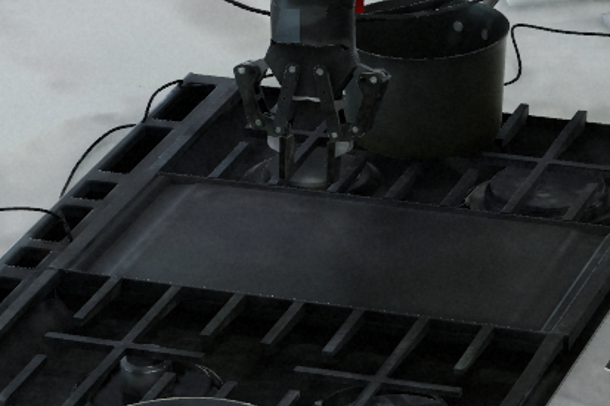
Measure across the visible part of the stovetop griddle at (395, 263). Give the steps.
Physical size ≈ 50.0 cm
Edges: (87, 226), (609, 290)
Size in pixels = √((609 - 87)² + (290 - 226)²) = 526 px
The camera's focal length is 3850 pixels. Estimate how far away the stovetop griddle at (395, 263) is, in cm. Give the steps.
Depth = focal length × physical size / size in pixels = 3850 × 50.0 / 526 = 366.0 cm
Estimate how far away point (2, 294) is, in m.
3.497
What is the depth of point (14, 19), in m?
4.169
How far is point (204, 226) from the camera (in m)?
3.581
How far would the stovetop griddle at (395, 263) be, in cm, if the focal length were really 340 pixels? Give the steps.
Depth = focal length × physical size / size in pixels = 340 × 50.0 / 526 = 32.3 cm
